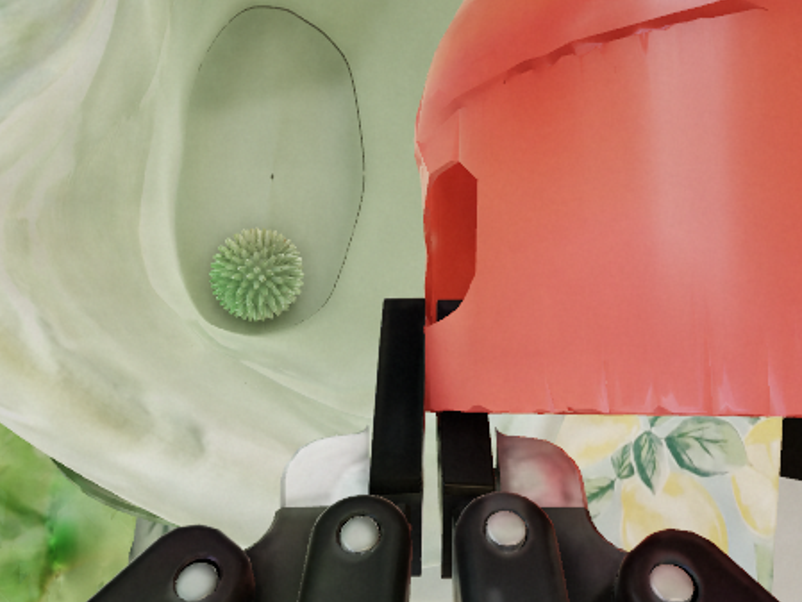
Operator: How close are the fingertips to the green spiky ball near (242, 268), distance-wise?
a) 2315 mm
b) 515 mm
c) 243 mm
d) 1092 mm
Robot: c
